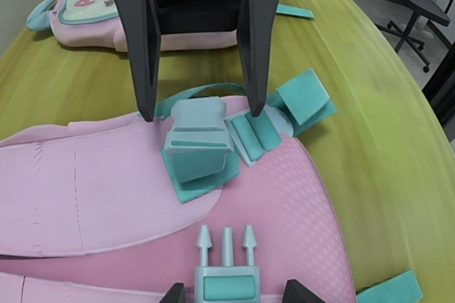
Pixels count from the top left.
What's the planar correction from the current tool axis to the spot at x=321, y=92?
63 mm right and 67 mm up

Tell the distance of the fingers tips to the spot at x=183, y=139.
about 61 mm

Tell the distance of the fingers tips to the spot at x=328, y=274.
about 45 mm

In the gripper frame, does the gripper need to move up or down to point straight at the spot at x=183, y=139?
up

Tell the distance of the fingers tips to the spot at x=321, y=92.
about 127 mm

